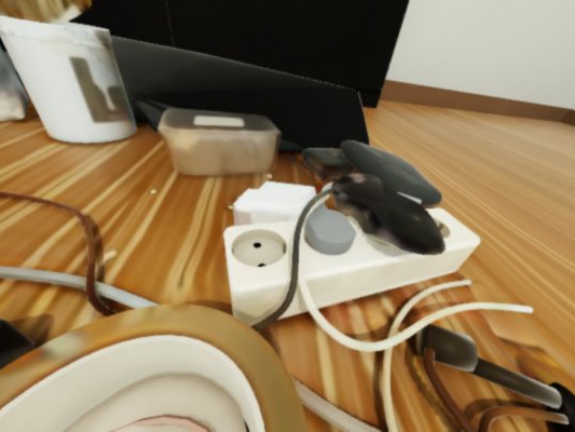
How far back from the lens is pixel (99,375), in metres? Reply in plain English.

0.088 m.

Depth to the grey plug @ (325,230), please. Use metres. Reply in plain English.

Approximately 0.141 m.

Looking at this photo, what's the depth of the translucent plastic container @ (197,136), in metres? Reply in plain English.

About 0.255 m from the camera.

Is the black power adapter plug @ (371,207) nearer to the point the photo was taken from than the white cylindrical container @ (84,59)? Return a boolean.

true

